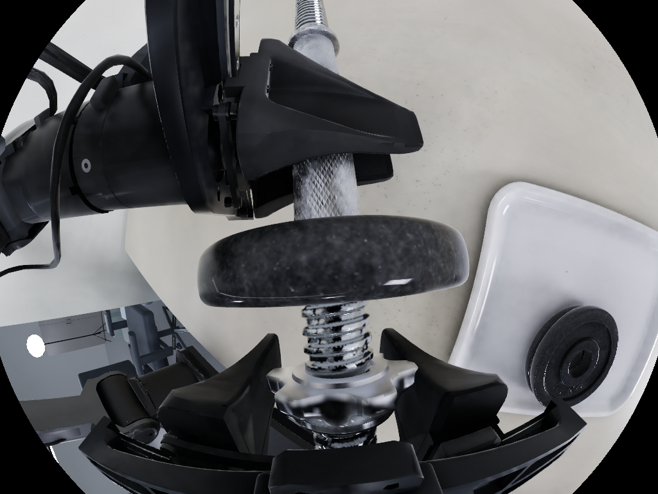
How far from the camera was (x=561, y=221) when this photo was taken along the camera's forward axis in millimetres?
130

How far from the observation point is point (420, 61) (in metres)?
0.18

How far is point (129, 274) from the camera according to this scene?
0.54m

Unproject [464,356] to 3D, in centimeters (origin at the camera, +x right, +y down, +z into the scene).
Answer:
(11.7, 9.4, 16.8)

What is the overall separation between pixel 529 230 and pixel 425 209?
0.308 ft

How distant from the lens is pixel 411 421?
6.6 centimetres

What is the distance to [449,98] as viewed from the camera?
0.557ft

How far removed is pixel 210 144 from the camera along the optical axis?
7.5 cm

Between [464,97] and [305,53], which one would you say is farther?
[464,97]

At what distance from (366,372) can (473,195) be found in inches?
6.58

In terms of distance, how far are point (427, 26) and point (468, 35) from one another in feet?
0.15

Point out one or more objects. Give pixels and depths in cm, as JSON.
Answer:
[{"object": "silver star nut", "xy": [376, 390], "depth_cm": 5.7}, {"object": "black plate", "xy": [229, 277], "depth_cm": 4.5}]

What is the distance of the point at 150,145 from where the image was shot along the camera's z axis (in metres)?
0.06

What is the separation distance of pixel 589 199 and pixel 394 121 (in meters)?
0.20

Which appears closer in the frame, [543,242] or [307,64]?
[307,64]

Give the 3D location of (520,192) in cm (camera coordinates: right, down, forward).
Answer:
(15.0, -4.2, 14.1)

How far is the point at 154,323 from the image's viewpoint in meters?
1.26

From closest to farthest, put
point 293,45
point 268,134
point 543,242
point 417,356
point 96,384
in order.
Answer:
point 268,134, point 417,356, point 293,45, point 543,242, point 96,384
